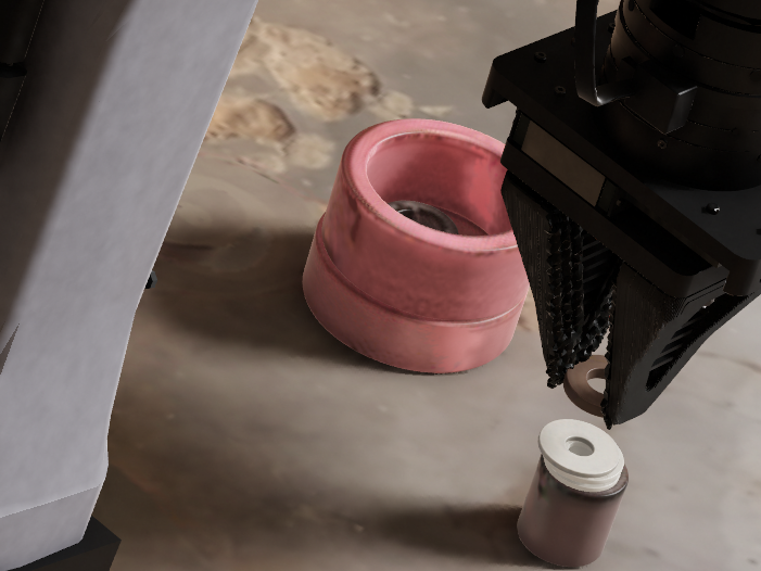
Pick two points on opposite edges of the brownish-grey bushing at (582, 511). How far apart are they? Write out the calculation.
Actual size: about 2.7 cm
Edges: (527, 492), (613, 522)
Apparent size = sqrt((613 - 527)^2 + (522 - 492)^2) = 91 px
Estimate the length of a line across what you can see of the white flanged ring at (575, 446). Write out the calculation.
Actual size: about 2.5 cm
Edges: (541, 429), (616, 467)
Apparent size = sqrt((616 - 541)^2 + (467 - 429)^2) = 84 px
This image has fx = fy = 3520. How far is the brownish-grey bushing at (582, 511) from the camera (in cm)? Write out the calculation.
Depth = focal length * actual size / apparent size = 3520 * 2.7 / 91 = 104.4 cm
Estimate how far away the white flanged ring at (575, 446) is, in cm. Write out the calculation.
Depth = focal length * actual size / apparent size = 3520 * 2.5 / 84 = 104.8 cm
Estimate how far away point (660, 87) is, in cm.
94.8
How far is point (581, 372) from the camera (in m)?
1.050
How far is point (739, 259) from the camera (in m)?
0.952
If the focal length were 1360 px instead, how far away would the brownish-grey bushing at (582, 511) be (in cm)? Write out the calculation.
Depth = focal length * actual size / apparent size = 1360 * 2.7 / 91 = 40.4 cm
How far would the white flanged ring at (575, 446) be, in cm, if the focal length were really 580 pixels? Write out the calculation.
Depth = focal length * actual size / apparent size = 580 * 2.5 / 84 = 17.3 cm
